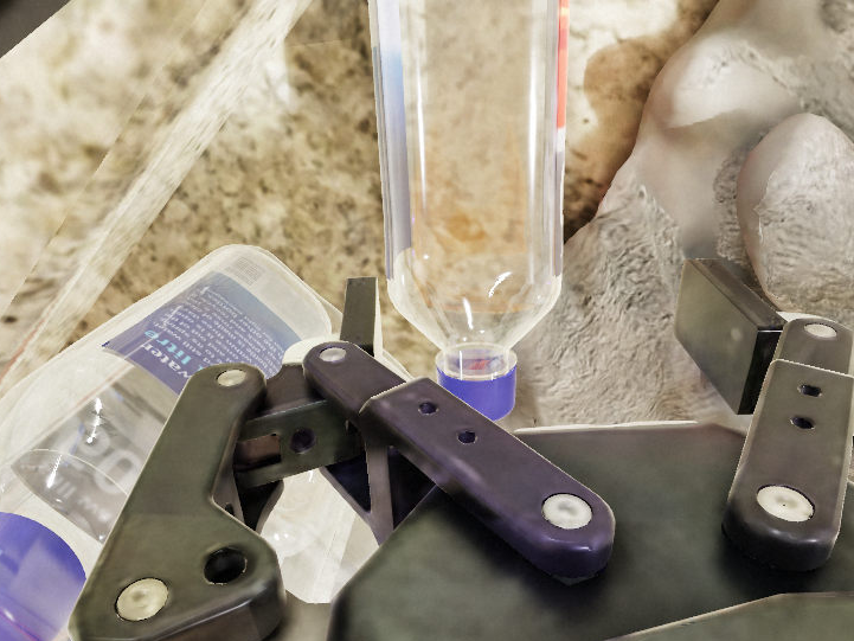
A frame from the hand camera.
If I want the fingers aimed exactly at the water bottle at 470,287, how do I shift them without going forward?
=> 0.9 centimetres left; 1.4 centimetres down
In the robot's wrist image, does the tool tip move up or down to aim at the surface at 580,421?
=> Down
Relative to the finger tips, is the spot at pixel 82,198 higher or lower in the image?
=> Higher
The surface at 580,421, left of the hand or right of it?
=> Right
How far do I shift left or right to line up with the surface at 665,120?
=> 5.7 centimetres right
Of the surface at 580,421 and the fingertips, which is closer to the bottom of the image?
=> The surface at 580,421
